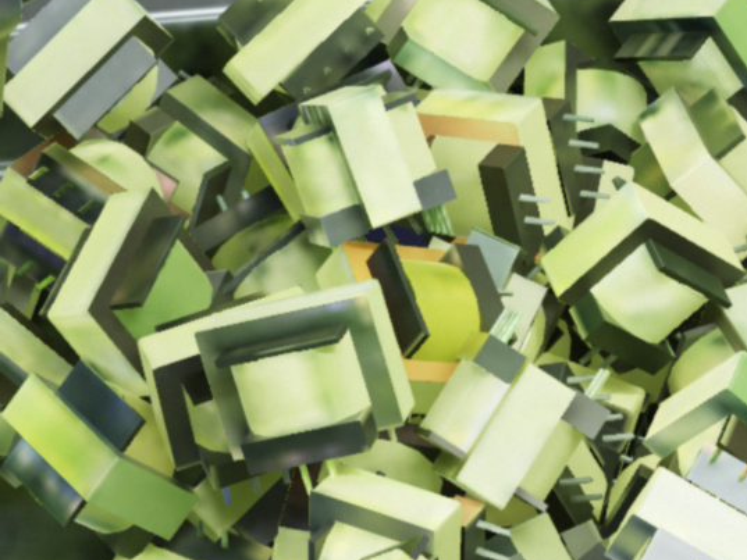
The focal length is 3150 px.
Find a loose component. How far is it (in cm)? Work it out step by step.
Location: (379, 167)
Endpoints: (299, 194), (429, 150)
Size in pixels = √((429 - 299)² + (194 - 150)²) = 137 px
True size ≈ 2.0 cm
Depth = focal length · true size / size in pixels = 3150 · 2.0 / 137 = 46.0 cm
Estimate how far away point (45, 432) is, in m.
0.441
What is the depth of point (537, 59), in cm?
49.5
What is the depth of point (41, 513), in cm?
46.7
